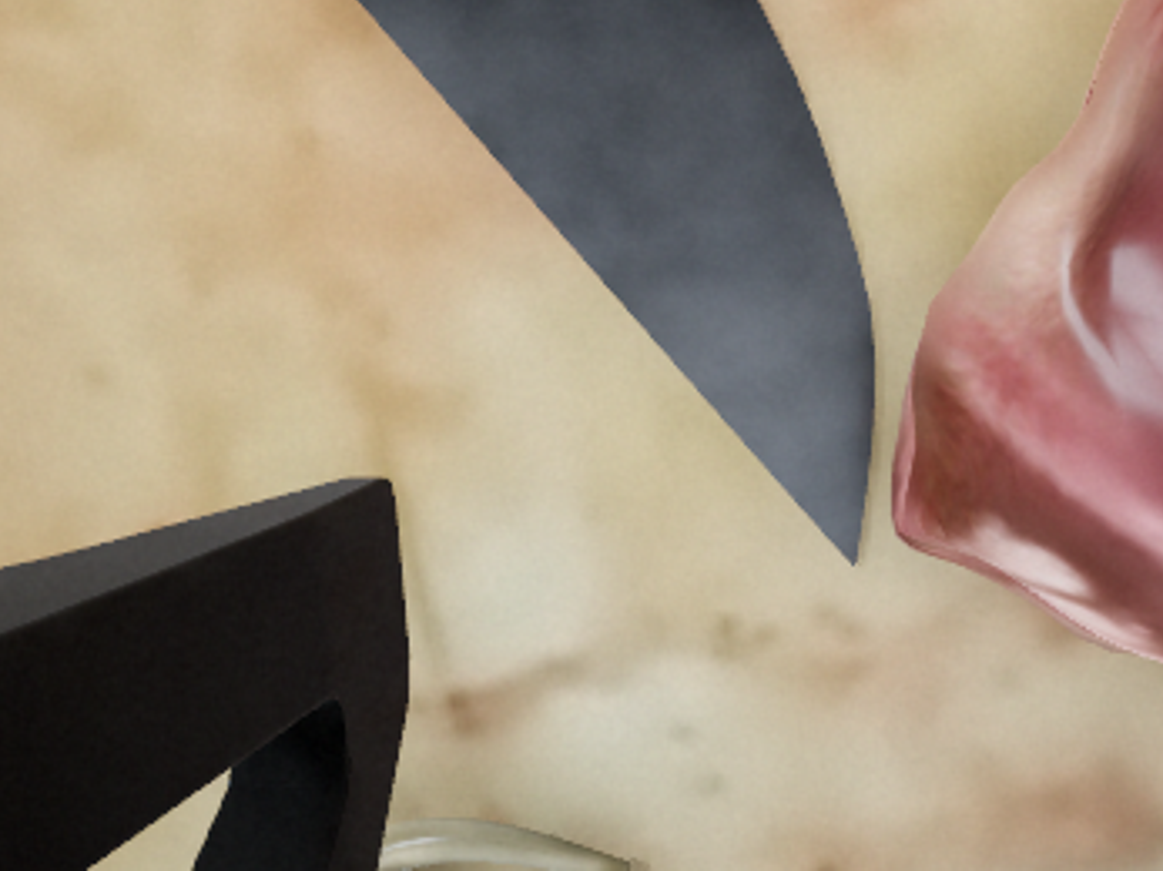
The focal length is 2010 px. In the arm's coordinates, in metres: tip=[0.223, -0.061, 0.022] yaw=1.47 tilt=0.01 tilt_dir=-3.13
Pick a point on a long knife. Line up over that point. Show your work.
Long knife: pixel (698, 172)
Spot straight below the gripper: (838, 150)
Error right in the picture ~ -0.013 m
Error up in the picture ~ -0.001 m
Picture right, in the arm's axes = (cos(yaw), sin(yaw)) = (cos(1.47), sin(1.47)) = (0.101, 0.995)
Picture up, in the arm's axes = (-sin(yaw), cos(yaw)) = (-0.995, 0.101)
Move = error right * picture right + error up * picture up = -0.013 * (0.101, 0.995) + (-0.001) * (-0.995, 0.101) = (0.000, -0.013) m
Goal = tip + move = (0.223, -0.061) + (0.000, -0.013) = (0.223, -0.074) m
Distance to move = sqrt(0.000**2 + (-0.013)**2) = 0.013 m
Lined up before moving (within 0.02 m)? 0.013 < 0.02, so yes
